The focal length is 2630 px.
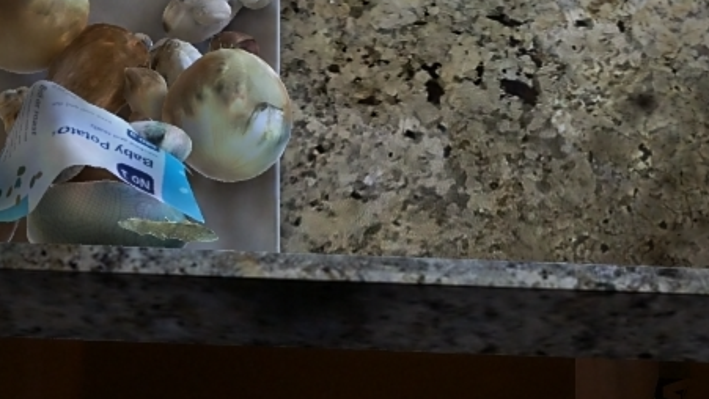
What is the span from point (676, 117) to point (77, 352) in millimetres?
913

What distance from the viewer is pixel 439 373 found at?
2.77 meters

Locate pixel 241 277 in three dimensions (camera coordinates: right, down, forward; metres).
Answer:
(-0.077, 0.053, 1.812)

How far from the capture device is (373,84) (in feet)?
6.60

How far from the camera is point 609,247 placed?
194.1 cm

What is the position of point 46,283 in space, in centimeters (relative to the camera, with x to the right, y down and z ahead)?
(-21.2, 5.8, 182.9)

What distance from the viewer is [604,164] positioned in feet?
6.49

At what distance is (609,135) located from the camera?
199.0 cm

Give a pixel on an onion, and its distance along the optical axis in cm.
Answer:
(233, 132), 188.5 cm

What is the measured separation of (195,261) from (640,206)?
354mm

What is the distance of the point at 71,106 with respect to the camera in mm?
1834

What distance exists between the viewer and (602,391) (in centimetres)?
241.1

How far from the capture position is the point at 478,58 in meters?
2.02
